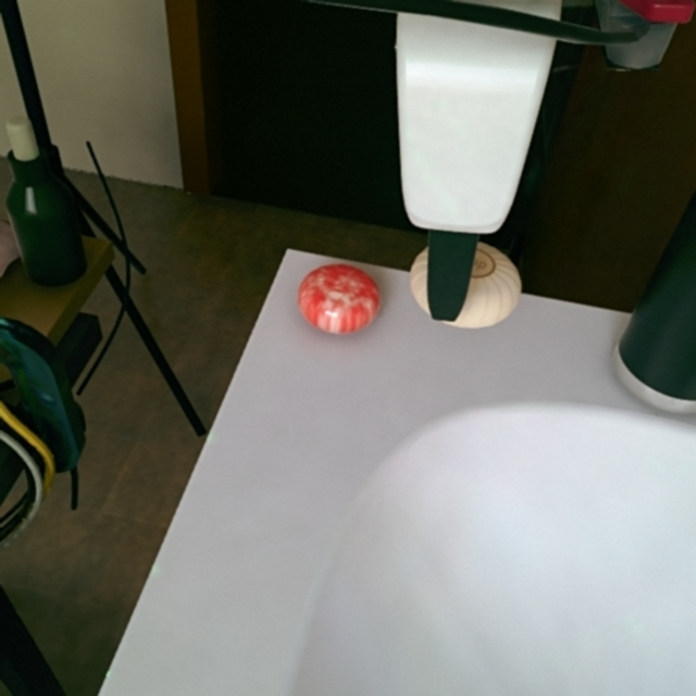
width (the red round soap at pixel 348,310)	5.1 cm
shallower of the red round soap at pixel 348,310 and the dark green bottle at pixel 42,250	the red round soap
the dark green bottle at pixel 42,250 grip opening	4.4 cm
3D distance between the red round soap at pixel 348,310 and the dark green bottle at pixel 42,250	23.0 cm
